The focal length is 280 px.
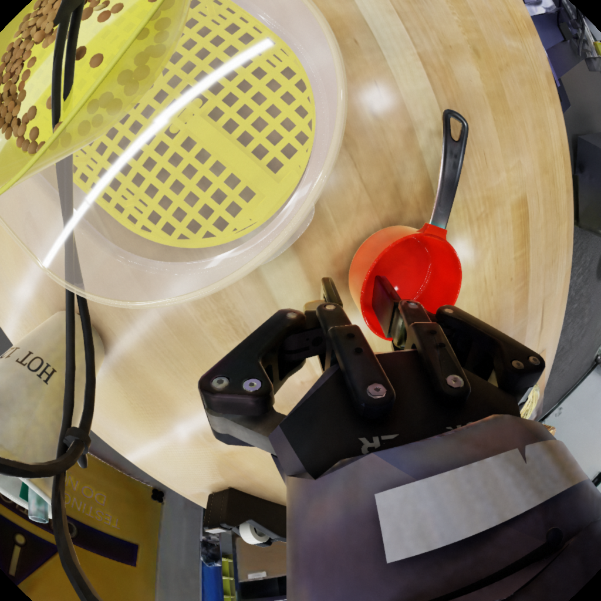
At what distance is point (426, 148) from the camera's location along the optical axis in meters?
0.152

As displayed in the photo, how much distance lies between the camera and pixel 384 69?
4.94 inches

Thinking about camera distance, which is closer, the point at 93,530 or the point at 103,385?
the point at 103,385

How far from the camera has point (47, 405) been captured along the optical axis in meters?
0.097

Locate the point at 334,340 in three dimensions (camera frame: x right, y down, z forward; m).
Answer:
(0.012, 0.014, 0.097)

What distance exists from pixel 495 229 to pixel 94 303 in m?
0.319

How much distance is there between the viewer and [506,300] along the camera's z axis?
8.79 inches

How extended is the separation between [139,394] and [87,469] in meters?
0.860

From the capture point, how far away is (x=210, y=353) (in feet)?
0.647

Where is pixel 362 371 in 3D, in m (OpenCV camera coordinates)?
(0.018, 0.021, 0.080)

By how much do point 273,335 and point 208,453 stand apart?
0.758 ft

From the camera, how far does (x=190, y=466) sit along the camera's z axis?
10.36 inches

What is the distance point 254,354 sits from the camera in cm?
9.3

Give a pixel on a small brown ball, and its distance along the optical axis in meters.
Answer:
[33,134], 0.057 meters

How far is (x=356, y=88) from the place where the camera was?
131mm

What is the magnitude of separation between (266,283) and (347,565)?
0.534 feet

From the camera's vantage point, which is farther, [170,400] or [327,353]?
[170,400]
